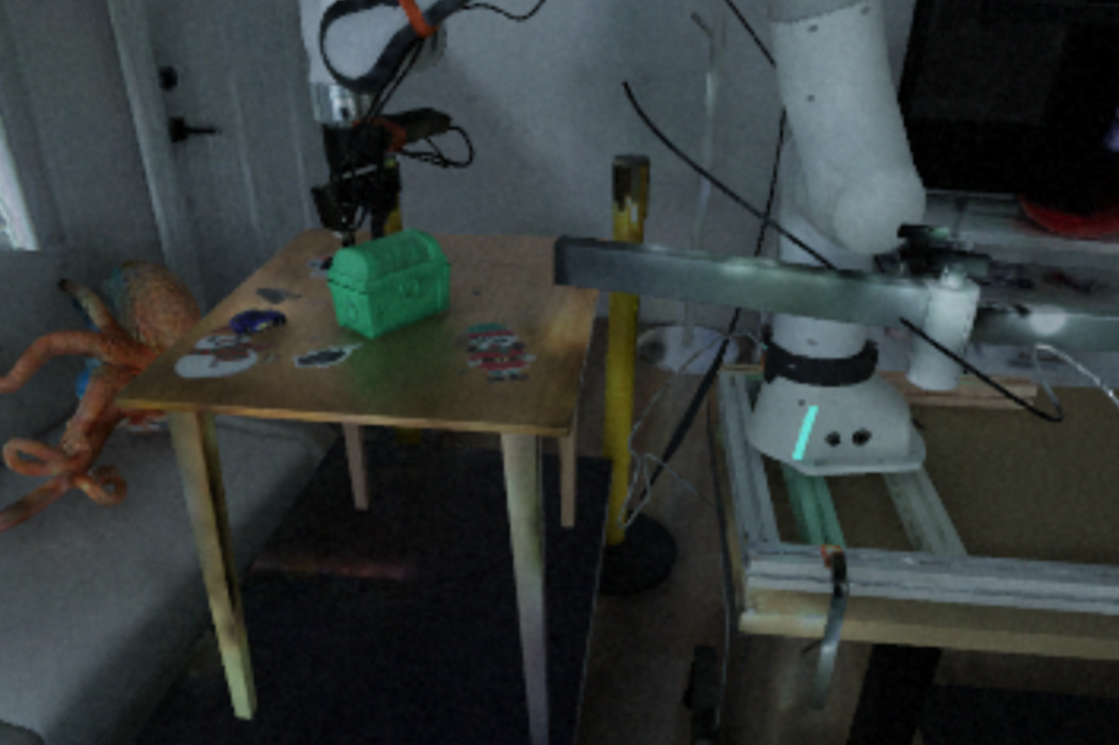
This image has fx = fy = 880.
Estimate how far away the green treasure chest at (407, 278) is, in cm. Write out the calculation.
True span ~ 15.4 cm
Opposite edges: (333, 301), (450, 266)
Apparent span = sqrt((450 - 333)**2 + (301 - 266)**2) = 122 px
Distance = focal length * true span / apparent span = 880 * 15.4 / 122 = 111.1 cm
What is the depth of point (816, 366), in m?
1.058
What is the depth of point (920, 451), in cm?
112.4
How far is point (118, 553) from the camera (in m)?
1.558
